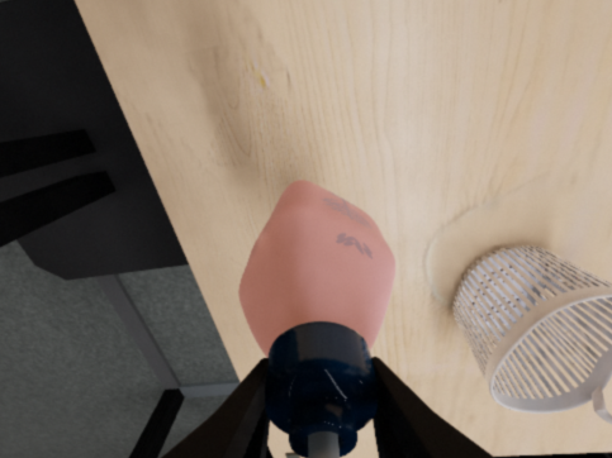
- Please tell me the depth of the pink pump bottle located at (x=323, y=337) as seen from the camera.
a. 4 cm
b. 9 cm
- b. 9 cm
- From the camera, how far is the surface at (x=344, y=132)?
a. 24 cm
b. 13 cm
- a. 24 cm
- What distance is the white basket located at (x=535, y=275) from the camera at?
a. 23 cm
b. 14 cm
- a. 23 cm
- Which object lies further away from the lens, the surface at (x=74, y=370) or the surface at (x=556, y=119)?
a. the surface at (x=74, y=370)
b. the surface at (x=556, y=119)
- a. the surface at (x=74, y=370)
